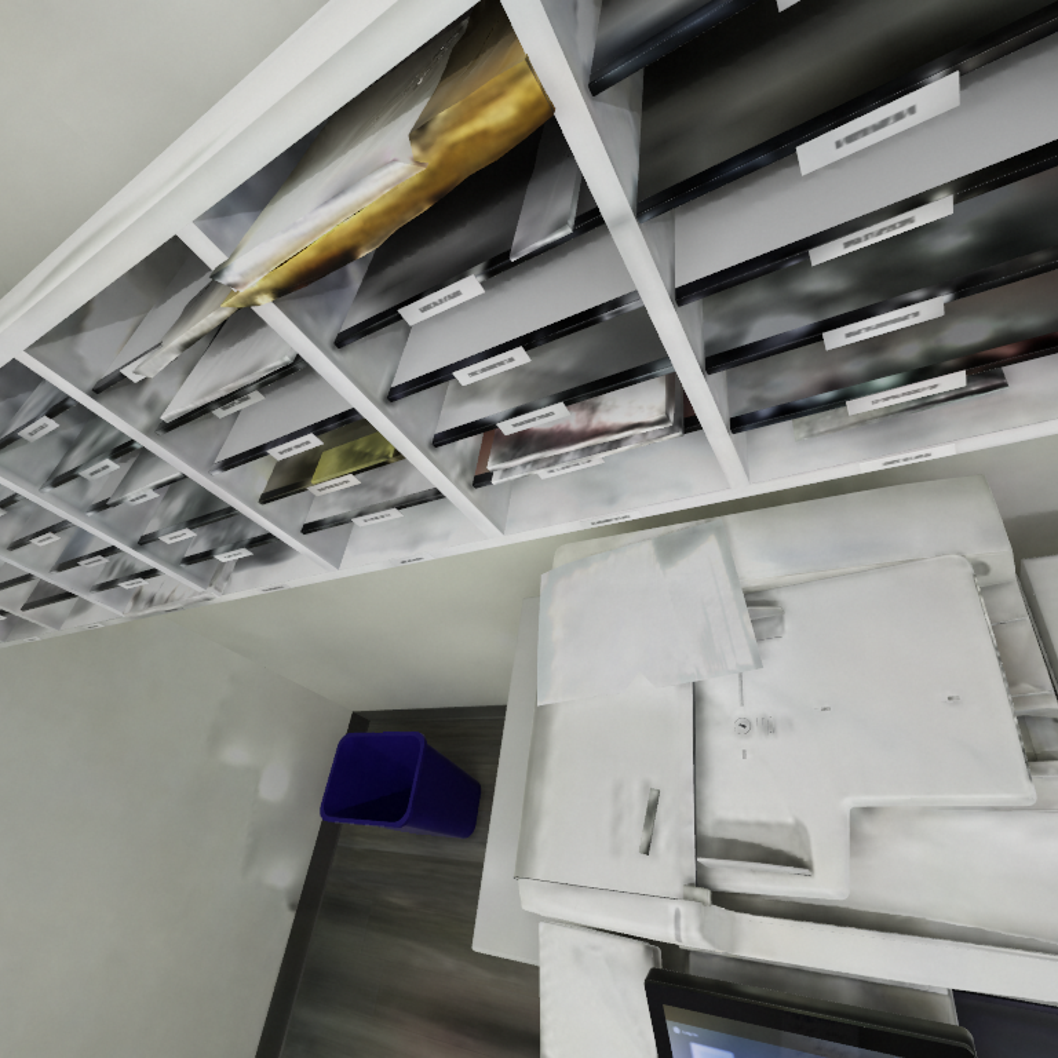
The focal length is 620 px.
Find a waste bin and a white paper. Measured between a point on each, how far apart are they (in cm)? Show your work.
Waste bin: pixel (426, 788), depth ≈ 184.4 cm
White paper: pixel (660, 624), depth ≈ 77.3 cm
Offset in the image plane ≈ 76.7 cm
Depth offset = 184.4 − 77.3 = 107.1 cm
Distance = √(offset in the image plane² + depth offset²) = √(76.7² + 107.1²) = 131.7 cm
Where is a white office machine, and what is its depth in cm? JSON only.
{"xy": [894, 780], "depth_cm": 58.0}
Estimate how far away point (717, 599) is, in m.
0.749
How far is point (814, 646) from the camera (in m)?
0.685
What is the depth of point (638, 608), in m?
0.800
